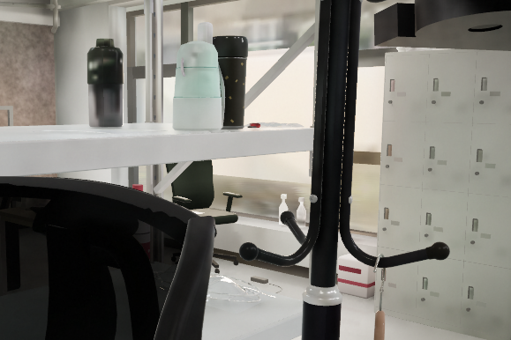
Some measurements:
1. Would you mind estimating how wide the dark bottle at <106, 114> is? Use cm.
8 centimetres.
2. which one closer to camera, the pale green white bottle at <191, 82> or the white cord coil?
The pale green white bottle.
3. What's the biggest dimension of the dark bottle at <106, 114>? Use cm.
20 centimetres.
